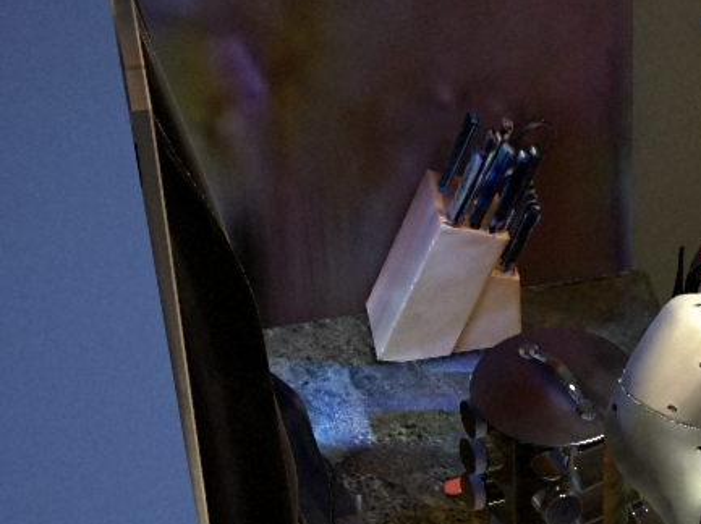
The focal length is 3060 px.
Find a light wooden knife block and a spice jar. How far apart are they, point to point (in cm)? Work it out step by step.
Light wooden knife block: pixel (428, 312), depth ≈ 377.2 cm
Spice jar: pixel (559, 515), depth ≈ 331.0 cm
Offset in the image plane ≈ 29.3 cm
Depth offset = 377.2 - 331.0 = 46.2 cm
Straight-line distance = sqrt(offset in the image plane^2 + depth offset^2) = sqrt(29.3^2 + 46.2^2) = 54.7 cm
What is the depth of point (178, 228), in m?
2.630
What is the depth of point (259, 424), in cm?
280.5
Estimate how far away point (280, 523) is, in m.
2.884
